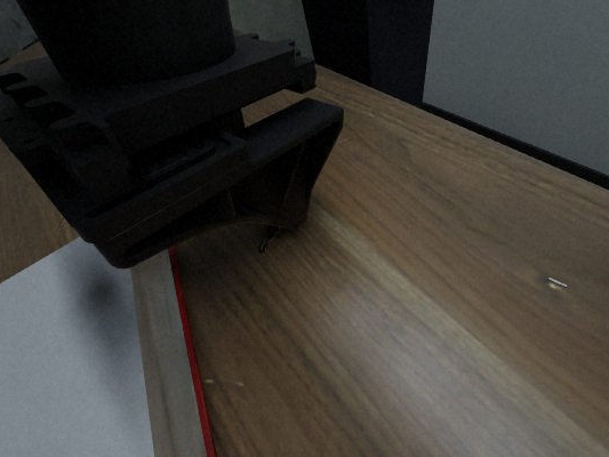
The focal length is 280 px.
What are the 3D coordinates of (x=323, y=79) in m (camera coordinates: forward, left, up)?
(0.262, -0.018, 0.137)

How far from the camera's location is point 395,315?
147 mm

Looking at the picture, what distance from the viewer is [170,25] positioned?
0.072 m

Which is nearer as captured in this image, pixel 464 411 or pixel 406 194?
pixel 464 411

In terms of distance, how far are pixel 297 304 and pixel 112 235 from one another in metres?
0.113

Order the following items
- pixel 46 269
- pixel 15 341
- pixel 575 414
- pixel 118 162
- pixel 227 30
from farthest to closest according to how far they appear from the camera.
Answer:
1. pixel 46 269
2. pixel 15 341
3. pixel 575 414
4. pixel 227 30
5. pixel 118 162

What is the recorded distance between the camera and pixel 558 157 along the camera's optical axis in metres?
0.997

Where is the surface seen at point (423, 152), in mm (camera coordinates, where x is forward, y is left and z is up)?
(193, -80, 51)

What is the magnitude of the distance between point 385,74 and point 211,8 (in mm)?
460

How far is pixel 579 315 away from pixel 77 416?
0.227 metres

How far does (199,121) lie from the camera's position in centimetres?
8.1

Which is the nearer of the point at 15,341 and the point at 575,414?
the point at 575,414

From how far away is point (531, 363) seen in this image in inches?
4.89

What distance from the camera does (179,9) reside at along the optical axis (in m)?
0.072

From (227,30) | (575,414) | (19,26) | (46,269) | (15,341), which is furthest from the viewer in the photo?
(19,26)

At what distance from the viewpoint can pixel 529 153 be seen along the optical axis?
41.83 inches

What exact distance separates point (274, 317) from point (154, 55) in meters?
0.132

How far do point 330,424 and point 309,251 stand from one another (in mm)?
89

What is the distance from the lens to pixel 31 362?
14.3cm

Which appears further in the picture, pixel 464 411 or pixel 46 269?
pixel 46 269

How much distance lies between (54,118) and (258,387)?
0.139m

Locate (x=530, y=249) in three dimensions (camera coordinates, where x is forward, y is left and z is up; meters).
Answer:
(0.147, -0.114, -0.011)

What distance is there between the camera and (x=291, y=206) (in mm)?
157
